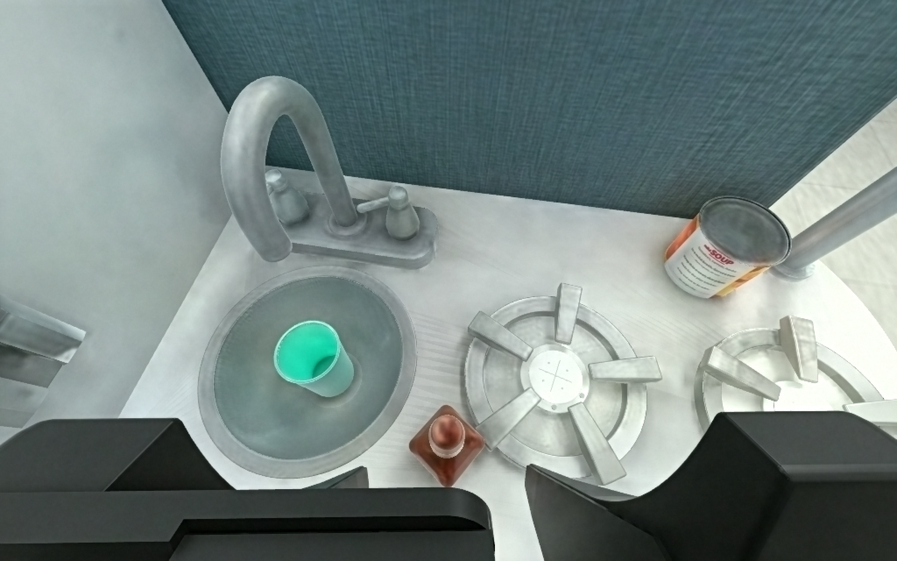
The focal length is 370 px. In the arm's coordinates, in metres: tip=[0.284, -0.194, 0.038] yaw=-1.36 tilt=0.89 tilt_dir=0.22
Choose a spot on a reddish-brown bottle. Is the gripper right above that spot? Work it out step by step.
Reddish-brown bottle: at (450, 441)
Spot straight below the gripper: (446, 476)
Gap right in the image ~ 0.002 m
Gap up in the image ~ 0.013 m
Image right, in the arm's axes = (cos(yaw), sin(yaw)) = (cos(-1.36), sin(-1.36)) = (0.209, -0.978)
Image up, in the arm's axes = (-sin(yaw), cos(yaw)) = (0.978, 0.209)
Move = gap right * image right + gap up * image up = 0.002 * (0.209, -0.978) + 0.013 * (0.978, 0.209) = (0.013, 0.001) m
New position = tip + move = (0.284, -0.194) + (0.013, 0.001) = (0.297, -0.193) m
Length of the move = sqrt(0.013**2 + 0.001**2) = 0.013 m
Lined up (within 0.02 m)? 0.013 < 0.02, so yes
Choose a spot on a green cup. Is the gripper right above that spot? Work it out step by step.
Green cup: at (311, 342)
Spot straight below the gripper: (446, 476)
Gap right in the image ~ -0.112 m
Gap up in the image ~ 0.101 m
Image right, in the arm's axes = (cos(yaw), sin(yaw)) = (cos(-1.36), sin(-1.36)) = (0.209, -0.978)
Image up, in the arm's axes = (-sin(yaw), cos(yaw)) = (0.978, 0.209)
Move = gap right * image right + gap up * image up = -0.112 * (0.209, -0.978) + 0.101 * (0.978, 0.209) = (0.075, 0.131) m
New position = tip + move = (0.284, -0.194) + (0.075, 0.131) = (0.359, -0.063) m
Length of the move = sqrt(0.075**2 + 0.131**2) = 0.151 m
Lined up (within 0.02 m)? 0.151 >= 0.02, so no
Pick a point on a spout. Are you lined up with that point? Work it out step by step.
Spout: at (249, 215)
Spot straight below the gripper: (446, 476)
Gap right in the image ~ -0.097 m
Gap up in the image ~ 0.113 m
Image right, in the arm's axes = (cos(yaw), sin(yaw)) = (cos(-1.36), sin(-1.36)) = (0.209, -0.978)
Image up, in the arm's axes = (-sin(yaw), cos(yaw)) = (0.978, 0.209)
Move = gap right * image right + gap up * image up = -0.097 * (0.209, -0.978) + 0.113 * (0.978, 0.209) = (0.090, 0.118) m
New position = tip + move = (0.284, -0.194) + (0.090, 0.118) = (0.374, -0.076) m
Length of the move = sqrt(0.090**2 + 0.118**2) = 0.148 m
Lined up (within 0.02 m)? 0.148 >= 0.02, so no
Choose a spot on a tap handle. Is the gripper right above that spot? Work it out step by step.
Tap handle: at (399, 202)
Spot straight below the gripper: (446, 476)
Gap right in the image ~ -0.036 m
Gap up in the image ~ 0.182 m
Image right, in the arm's axes = (cos(yaw), sin(yaw)) = (cos(-1.36), sin(-1.36)) = (0.209, -0.978)
Image up, in the arm's axes = (-sin(yaw), cos(yaw)) = (0.978, 0.209)
Move = gap right * image right + gap up * image up = -0.036 * (0.209, -0.978) + 0.182 * (0.978, 0.209) = (0.170, 0.073) m
New position = tip + move = (0.284, -0.194) + (0.170, 0.073) = (0.454, -0.121) m
Length of the move = sqrt(0.170**2 + 0.073**2) = 0.185 m
Lined up (within 0.02 m)? 0.185 >= 0.02, so no
